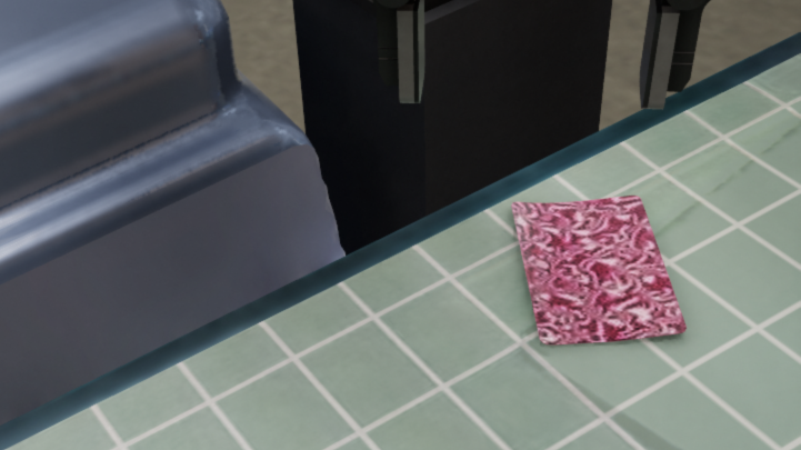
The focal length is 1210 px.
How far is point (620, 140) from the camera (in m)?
0.565
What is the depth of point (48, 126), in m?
0.628
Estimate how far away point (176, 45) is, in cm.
64.6
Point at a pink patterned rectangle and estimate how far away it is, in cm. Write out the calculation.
Position in the image: (597, 260)
Endpoints: (527, 282), (660, 254)
Size in the image = √((660 − 527)² + (282 − 254)²) = 136 px
Actual size ≈ 5.7 cm
Distance from the camera = focal length × actual size ÷ size in the image = 1210 × 5.7 ÷ 136 = 50.7 cm
